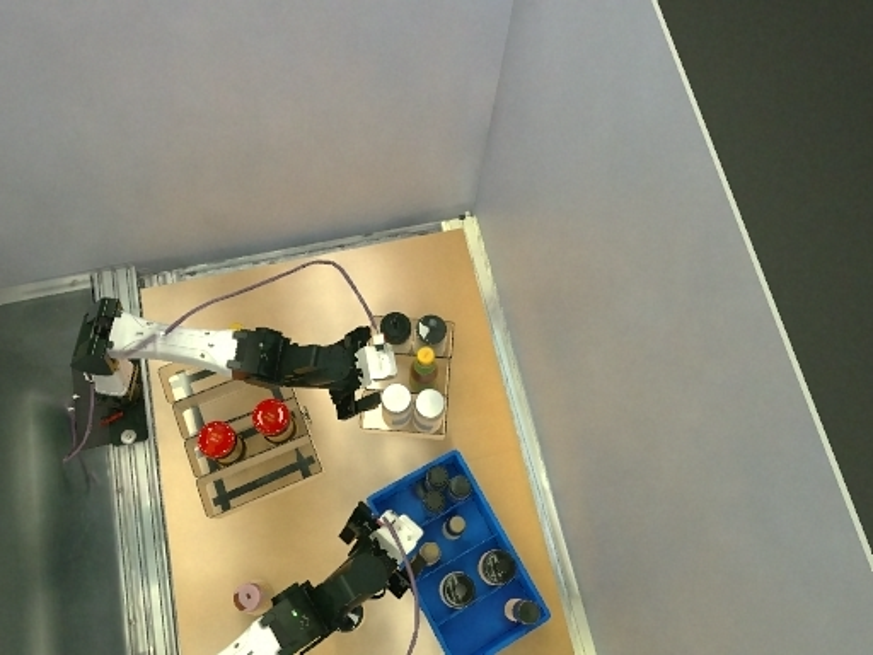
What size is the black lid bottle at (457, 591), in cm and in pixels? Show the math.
Real size ≈ 6.2 cm
Edge pixels: (457, 571), (457, 608)
Size in pixels = 608 - 571 = 37 px
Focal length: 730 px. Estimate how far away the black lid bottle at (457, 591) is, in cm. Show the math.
Depth = focal length * real size / size in pixels = 730 * 6.2 / 37 = 122.3 cm
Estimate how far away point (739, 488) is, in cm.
71.7
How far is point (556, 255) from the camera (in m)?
1.152
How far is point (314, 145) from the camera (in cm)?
134.5
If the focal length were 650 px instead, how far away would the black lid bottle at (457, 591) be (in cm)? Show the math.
Depth = focal length * real size / size in pixels = 650 * 6.2 / 37 = 108.9 cm
